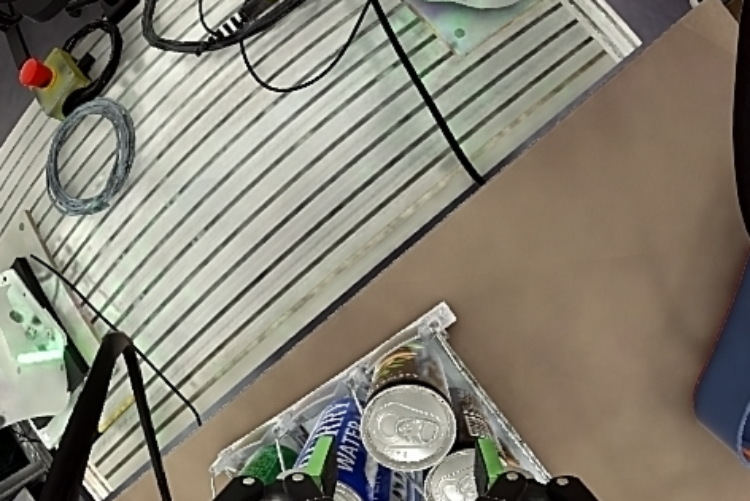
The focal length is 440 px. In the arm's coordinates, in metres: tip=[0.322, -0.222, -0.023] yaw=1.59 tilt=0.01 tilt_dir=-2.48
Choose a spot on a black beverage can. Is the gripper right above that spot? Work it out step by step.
Black beverage can: pixel (394, 428)
Going straight down, the gripper lands at: (406, 431)
Error right in the picture ~ -0.006 m
Error up in the picture ~ 0.003 m
Picture right, in the arm's axes = (cos(yaw), sin(yaw)) = (cos(1.59), sin(1.59)) = (-0.019, 1.000)
Picture up, in the arm's axes = (-sin(yaw), cos(yaw)) = (-1.000, -0.019)
Move = error right * picture right + error up * picture up = -0.006 * (-0.019, 1.000) + 0.003 * (-1.000, -0.019) = (-0.003, -0.006) m
Target = tip + move = (0.322, -0.222) + (-0.003, -0.006) = (0.319, -0.228) m
Distance to move = sqrt((-0.003)**2 + (-0.006)**2) = 0.007 m
Lined up (within 0.02 m)? 0.007 < 0.02, so yes
